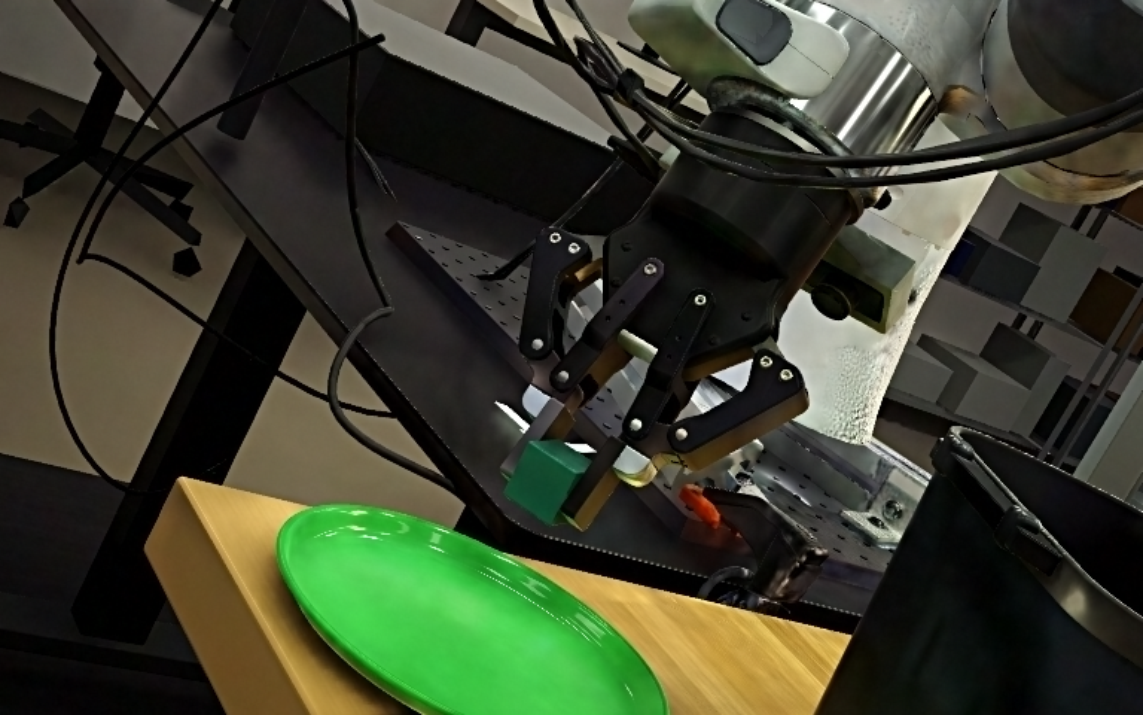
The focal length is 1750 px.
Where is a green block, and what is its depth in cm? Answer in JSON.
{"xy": [543, 486], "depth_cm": 70.5}
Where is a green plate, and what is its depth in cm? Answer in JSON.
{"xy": [474, 632], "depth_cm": 71.4}
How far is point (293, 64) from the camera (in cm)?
173.9
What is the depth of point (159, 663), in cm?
192.2
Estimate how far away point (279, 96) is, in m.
1.67
